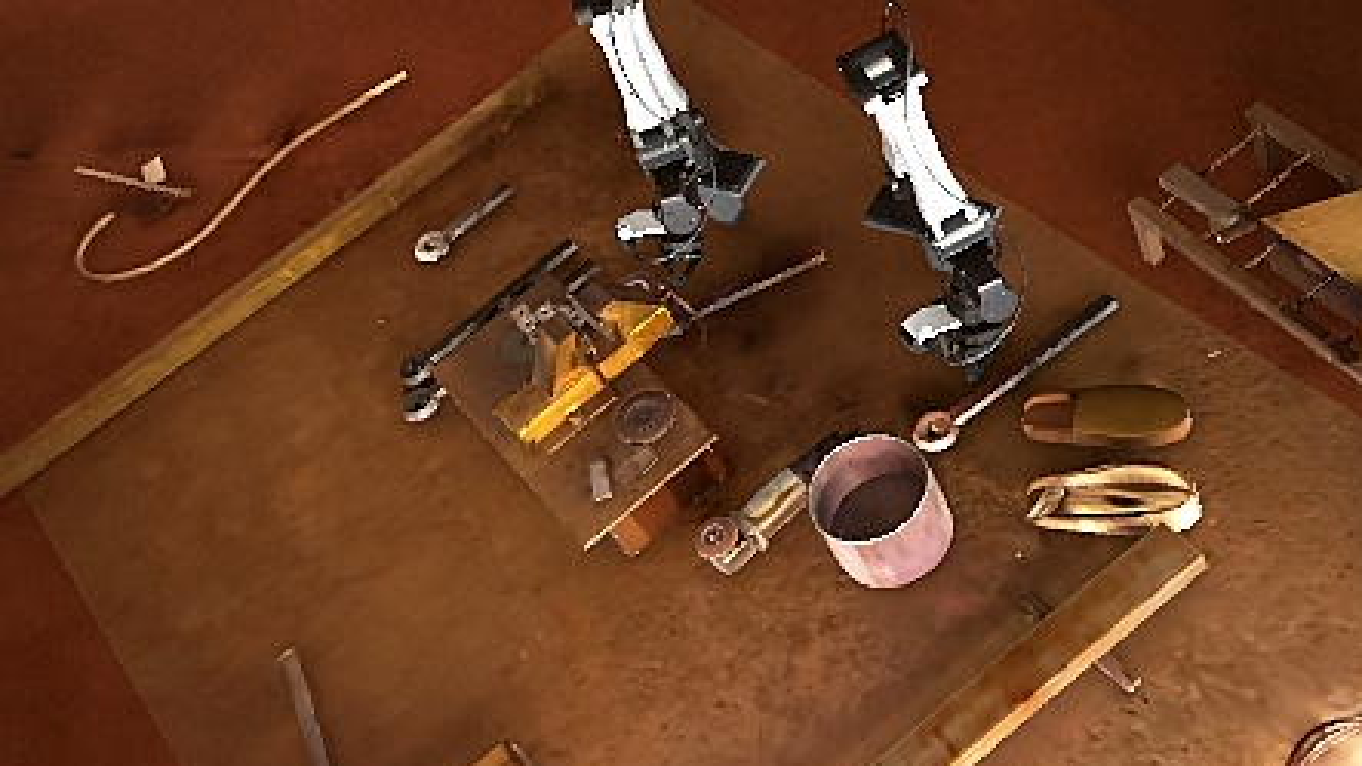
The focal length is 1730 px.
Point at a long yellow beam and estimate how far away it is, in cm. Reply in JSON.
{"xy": [198, 339], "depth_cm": 333.6}
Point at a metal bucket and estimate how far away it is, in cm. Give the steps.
Location: (880, 524)
Endpoints: (845, 443), (914, 581)
Apparent size = sqrt((914 - 845)^2 + (581 - 443)^2) = 154 px
Physical size ≈ 22.2 cm
Depth = focal length * physical size / apparent size = 1730 * 22.2 / 154 = 249.4 cm
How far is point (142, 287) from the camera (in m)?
3.534
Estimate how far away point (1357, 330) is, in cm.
243.8
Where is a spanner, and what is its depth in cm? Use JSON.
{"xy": [994, 386], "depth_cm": 259.4}
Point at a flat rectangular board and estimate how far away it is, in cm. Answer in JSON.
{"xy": [634, 509], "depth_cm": 263.6}
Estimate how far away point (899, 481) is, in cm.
252.9
